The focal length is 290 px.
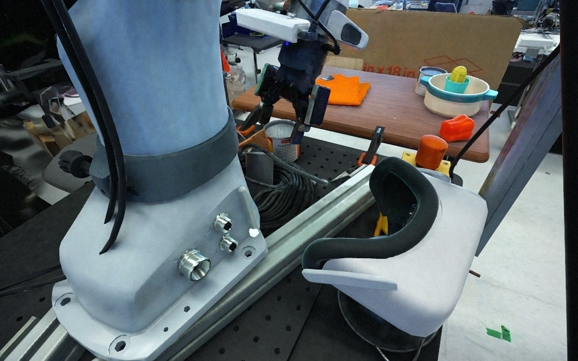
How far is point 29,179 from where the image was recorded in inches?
69.20

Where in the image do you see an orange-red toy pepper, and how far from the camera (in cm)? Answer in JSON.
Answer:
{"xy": [453, 128], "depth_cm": 56.8}

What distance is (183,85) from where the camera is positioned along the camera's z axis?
0.665ft

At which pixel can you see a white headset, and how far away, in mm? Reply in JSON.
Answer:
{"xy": [425, 290], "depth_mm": 217}

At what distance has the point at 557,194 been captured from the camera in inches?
61.38

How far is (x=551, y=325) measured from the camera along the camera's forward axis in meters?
1.036

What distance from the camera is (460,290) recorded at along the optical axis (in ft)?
0.737

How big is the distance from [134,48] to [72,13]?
46 mm

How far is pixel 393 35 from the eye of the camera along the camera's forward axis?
33.51 inches

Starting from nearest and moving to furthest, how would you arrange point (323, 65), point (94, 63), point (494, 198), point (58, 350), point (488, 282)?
point (94, 63)
point (58, 350)
point (494, 198)
point (323, 65)
point (488, 282)

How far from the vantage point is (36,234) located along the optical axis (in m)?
0.444

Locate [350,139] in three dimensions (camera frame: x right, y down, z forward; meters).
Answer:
(0.428, -0.286, 2.037)

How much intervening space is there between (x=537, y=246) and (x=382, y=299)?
1.500 m

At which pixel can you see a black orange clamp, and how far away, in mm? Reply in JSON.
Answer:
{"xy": [377, 137], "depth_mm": 537}

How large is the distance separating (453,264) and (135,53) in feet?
0.901

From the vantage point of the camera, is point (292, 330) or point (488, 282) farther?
point (488, 282)

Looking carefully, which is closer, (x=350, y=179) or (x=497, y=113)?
(x=497, y=113)

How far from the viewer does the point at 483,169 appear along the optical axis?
1743 mm

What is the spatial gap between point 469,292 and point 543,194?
33.90 inches

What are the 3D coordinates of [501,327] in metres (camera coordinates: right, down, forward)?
(0.752, 0.520, 1.033)
